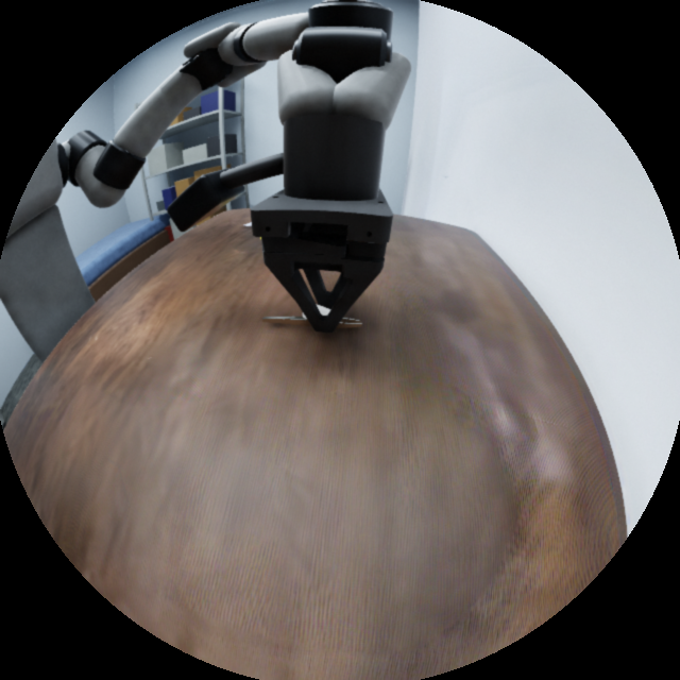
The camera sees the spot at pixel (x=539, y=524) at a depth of 3 inches.
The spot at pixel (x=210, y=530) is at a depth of 3 inches.
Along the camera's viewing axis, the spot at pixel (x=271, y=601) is 2 inches out.
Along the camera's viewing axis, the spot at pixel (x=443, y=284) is 10 inches out.
